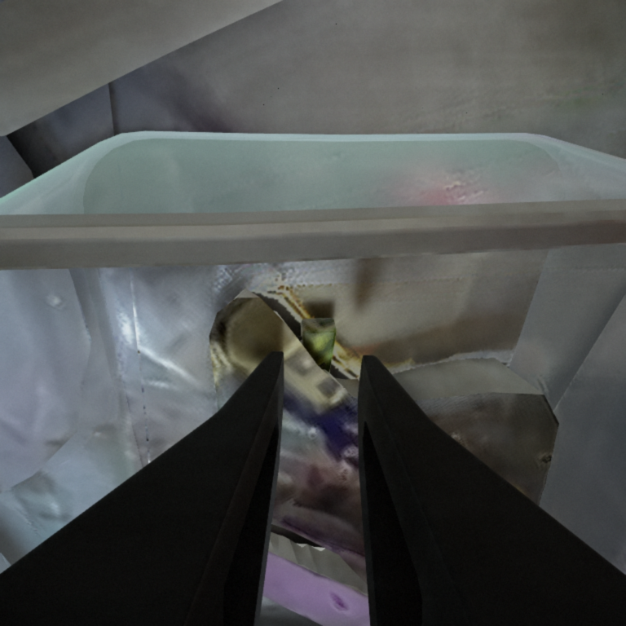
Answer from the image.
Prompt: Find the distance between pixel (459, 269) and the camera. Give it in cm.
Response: 12.4 cm

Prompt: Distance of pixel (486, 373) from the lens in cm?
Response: 13.1 cm

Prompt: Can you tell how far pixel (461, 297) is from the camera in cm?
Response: 12.9 cm

